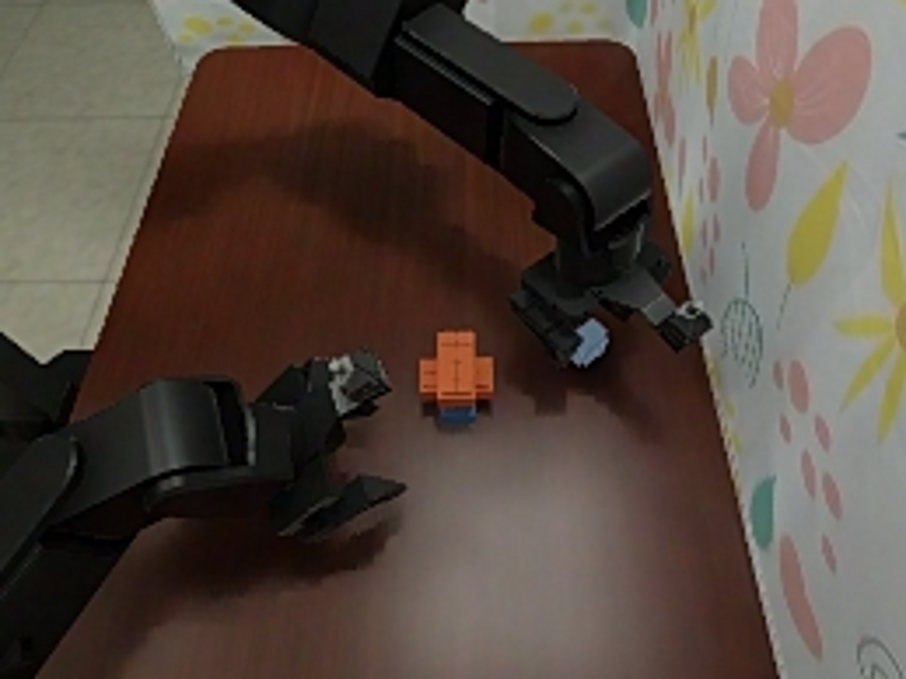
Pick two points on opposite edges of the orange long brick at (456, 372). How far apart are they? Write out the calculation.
Actual span ≈ 6.3 cm
Endpoints: (456, 333), (456, 405)
Span in the image = 405 - 333 = 72 px
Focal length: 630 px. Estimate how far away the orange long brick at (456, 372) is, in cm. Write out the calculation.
Distance = focal length * actual span / span in the image = 630 * 6.3 / 72 = 55.1 cm
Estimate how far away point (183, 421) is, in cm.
36.6
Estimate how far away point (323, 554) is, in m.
0.515
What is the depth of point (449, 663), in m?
0.470
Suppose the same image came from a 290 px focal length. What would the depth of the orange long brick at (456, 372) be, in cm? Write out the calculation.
Distance = focal length * actual span / span in the image = 290 * 6.3 / 72 = 25.4 cm
